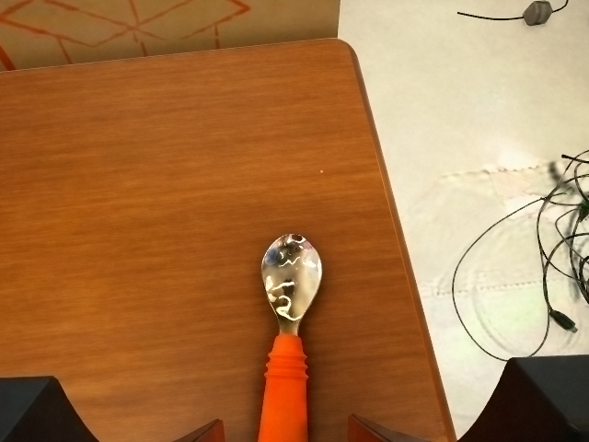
In this picture, how far from the camera is the spoon @ 304,266? Round it. Use a full sentence. The spoon @ 304,266 sits 7 inches from the camera.
From the camera, how far is the spot at 51,127? Round it. Use a full sentence. The spot at 51,127 lies at roughly 9 inches from the camera.
Now determine: the spot at 358,433 or the spot at 515,424, which is farther from the camera? Use a full sentence. Of the spot at 358,433 and the spot at 515,424, the more distant from the viewpoint is the spot at 358,433.
Estimate, in the real 3D scene, the distance from the spot at 300,143 to the spoon @ 304,266. Round it. Use a full sentence. A string stretched from the spot at 300,143 to the spoon @ 304,266 would measure 3 inches.
